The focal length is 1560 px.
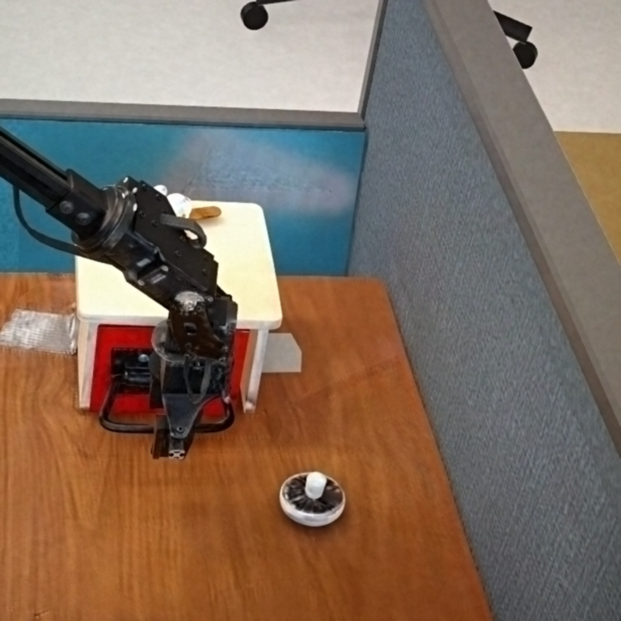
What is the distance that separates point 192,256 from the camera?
1001mm

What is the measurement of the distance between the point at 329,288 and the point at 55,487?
34.4cm

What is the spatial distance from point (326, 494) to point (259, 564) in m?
0.077

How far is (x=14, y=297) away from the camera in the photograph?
130.6 cm

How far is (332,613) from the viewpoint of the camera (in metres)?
1.092

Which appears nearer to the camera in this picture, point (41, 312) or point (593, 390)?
point (593, 390)

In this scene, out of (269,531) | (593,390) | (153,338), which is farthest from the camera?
(269,531)

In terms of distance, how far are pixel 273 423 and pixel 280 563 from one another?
0.146 m

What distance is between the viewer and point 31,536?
1.106 m

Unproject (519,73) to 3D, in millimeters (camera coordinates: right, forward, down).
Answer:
(160, 1193, -181)

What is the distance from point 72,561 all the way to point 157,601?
0.223 feet

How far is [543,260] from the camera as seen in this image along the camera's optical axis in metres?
1.017

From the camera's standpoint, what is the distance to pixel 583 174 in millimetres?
1720

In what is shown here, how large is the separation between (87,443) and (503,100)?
1.328ft

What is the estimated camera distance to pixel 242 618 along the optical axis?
1.076 meters

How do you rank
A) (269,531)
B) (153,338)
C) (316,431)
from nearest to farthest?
(153,338) < (269,531) < (316,431)

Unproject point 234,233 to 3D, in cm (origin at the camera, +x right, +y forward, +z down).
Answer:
(-6.1, 124.8, -6.2)

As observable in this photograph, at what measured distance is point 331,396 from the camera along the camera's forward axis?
126.8 cm

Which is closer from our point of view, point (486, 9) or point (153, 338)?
point (153, 338)

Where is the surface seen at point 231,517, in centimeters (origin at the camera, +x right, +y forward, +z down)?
(-5.8, 114.8, 15.2)

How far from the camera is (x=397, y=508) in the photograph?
1181 millimetres

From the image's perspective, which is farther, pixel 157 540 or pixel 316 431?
pixel 316 431

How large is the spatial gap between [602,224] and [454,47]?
49.1cm
